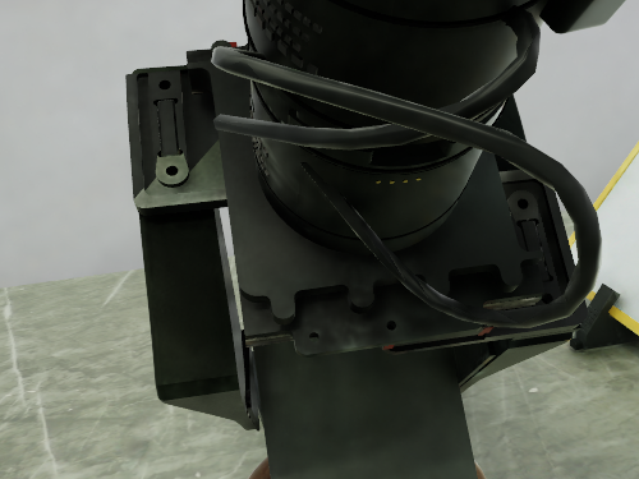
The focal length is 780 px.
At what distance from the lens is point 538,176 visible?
0.324 ft

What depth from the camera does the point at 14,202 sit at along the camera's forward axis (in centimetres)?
60.7

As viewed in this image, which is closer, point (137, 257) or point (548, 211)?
point (548, 211)

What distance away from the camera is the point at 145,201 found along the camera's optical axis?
0.221 metres

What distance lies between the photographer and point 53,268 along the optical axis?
2.069 feet

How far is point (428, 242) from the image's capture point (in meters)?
0.202

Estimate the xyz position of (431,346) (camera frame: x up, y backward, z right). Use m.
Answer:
(-0.030, -0.211, 0.031)

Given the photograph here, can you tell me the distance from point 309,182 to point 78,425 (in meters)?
0.307

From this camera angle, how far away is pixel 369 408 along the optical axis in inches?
10.35

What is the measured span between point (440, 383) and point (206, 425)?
0.621 ft

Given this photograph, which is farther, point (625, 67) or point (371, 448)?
point (625, 67)

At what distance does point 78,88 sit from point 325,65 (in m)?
0.500

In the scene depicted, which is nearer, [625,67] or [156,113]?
[156,113]

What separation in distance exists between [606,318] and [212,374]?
0.321m

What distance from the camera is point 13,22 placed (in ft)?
1.856

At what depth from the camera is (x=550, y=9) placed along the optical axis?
0.406 ft

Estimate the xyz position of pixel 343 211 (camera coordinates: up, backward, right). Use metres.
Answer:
(0.006, -0.170, 0.005)
